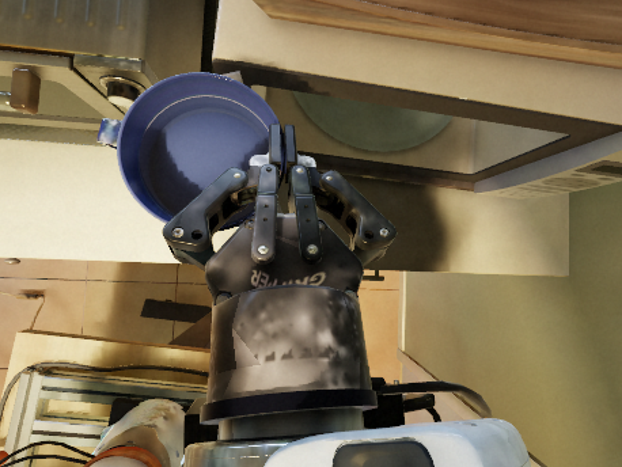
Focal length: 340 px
am i right that pixel (x=16, y=285) is further from camera than pixel (x=594, y=79)
Yes

In three-dimensional space, how far apart are pixel (x=526, y=239) and pixel (x=486, y=253)? Reply in plain English.
The direct distance between pixel (x=526, y=239) and pixel (x=486, y=253) works out to 8.7cm.

Say how much deeper pixel (x=526, y=239) sits than pixel (x=298, y=126). Reply in plain English.
Behind pixel (x=298, y=126), at a greater camera distance, sits pixel (x=526, y=239), by 9.2cm.

Distance of pixel (x=486, y=253) from the lens? Reply in plain English.
From the viewpoint of this photo, pixel (x=486, y=253) is 64.3cm away.

How far away from the viewer does pixel (x=78, y=155) sit? Reply in plain English.
In this image, the depth of pixel (x=78, y=155) is roughly 58.5cm.

Give me the range from the camera to pixel (x=501, y=169). Reply in plain English.
The range from the camera to pixel (x=501, y=169) is 52.5cm.

How far apart, point to point, are pixel (x=594, y=79) and pixel (x=16, y=285)? Reply in plain English.
The estimated distance from pixel (x=16, y=285) to pixel (x=594, y=79) is 186.9cm.

